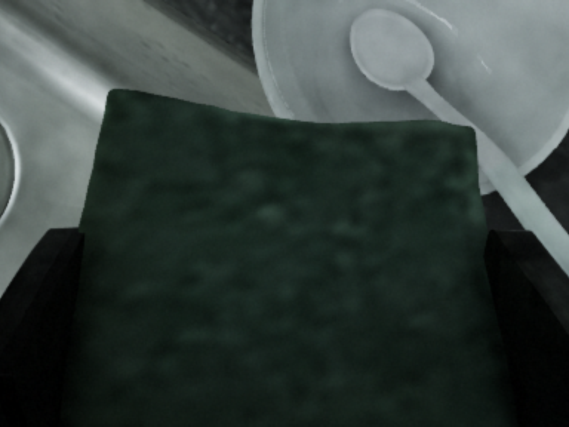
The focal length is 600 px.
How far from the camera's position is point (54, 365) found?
0.271ft

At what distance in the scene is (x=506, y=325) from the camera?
0.098m

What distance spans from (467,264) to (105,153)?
0.219 feet

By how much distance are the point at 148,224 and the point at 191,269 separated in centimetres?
1.1

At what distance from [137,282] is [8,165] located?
329 mm

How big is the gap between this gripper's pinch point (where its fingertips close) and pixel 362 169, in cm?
2.2

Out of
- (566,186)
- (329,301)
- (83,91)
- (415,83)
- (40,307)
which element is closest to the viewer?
(40,307)

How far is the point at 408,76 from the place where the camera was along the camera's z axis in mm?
242

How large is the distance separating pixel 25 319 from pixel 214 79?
0.796 feet

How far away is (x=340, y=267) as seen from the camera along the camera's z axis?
0.105 meters

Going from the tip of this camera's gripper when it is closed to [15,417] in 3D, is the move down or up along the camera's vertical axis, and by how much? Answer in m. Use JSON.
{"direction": "down", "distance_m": 0.017}

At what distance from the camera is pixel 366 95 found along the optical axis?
252mm

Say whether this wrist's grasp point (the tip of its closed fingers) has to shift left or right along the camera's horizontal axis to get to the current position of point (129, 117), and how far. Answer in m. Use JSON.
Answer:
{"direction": "left", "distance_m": 0.029}

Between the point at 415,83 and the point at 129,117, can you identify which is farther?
the point at 415,83

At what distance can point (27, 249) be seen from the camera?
374mm

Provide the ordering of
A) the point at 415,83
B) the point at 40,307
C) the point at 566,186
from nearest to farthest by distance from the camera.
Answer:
the point at 40,307 < the point at 415,83 < the point at 566,186

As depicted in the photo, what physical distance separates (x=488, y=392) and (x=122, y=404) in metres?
0.056

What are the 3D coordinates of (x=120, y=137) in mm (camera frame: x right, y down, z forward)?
(-30, -14, 108)

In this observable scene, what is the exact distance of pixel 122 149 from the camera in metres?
0.107

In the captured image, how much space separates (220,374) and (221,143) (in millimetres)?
43

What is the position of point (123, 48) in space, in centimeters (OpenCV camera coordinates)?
(-9.2, -9.4, 34.0)

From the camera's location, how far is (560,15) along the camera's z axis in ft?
0.726

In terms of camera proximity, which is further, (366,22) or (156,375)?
(366,22)

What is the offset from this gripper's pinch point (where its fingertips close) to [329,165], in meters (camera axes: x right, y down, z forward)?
(0.008, -0.017, 0.000)

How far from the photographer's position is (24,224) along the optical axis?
1.236 feet

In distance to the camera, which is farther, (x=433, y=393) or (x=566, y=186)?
(x=566, y=186)

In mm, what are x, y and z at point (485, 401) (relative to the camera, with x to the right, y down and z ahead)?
(31, 29, 94)
